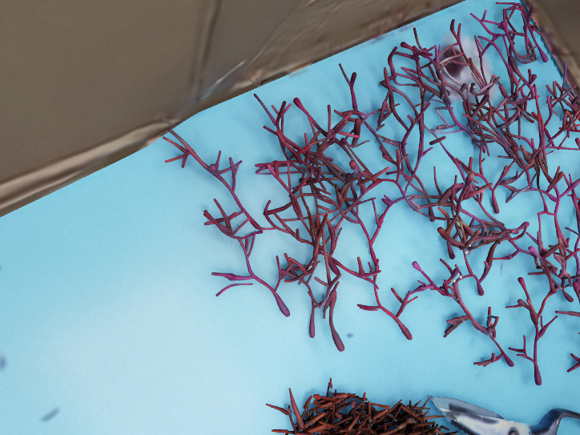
what's the real distance point <226, 356> to the twig at <511, 66>
(in centimetres)
=> 35.7
From the viewpoint of this shot, is point <138, 402> under 30 centimeters away? Reply YES or NO.
=> YES
Report the depth value at point <226, 356>. (in centimetres)
=> 24.2
delta depth the twig at <511, 66> vs point <221, 343>? (in centimetres)
=> 11.4
How much distance lies between point <221, 343> and point <94, 229>, point to point? (in centimetres)
=> 10.3
